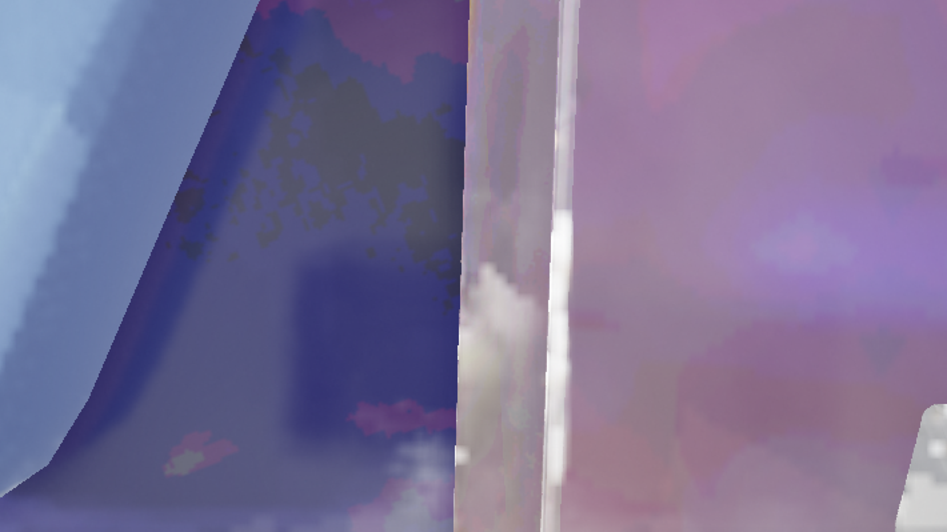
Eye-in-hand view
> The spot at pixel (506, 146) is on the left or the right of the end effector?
right
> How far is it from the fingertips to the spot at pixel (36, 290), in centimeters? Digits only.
7.6
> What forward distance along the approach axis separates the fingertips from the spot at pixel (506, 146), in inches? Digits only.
3.2
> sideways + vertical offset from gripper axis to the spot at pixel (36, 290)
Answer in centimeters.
5.3 to the left, 1.1 down
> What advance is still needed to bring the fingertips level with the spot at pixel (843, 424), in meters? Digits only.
0.048
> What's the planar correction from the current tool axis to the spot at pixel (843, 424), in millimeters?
62 to the right, 31 down
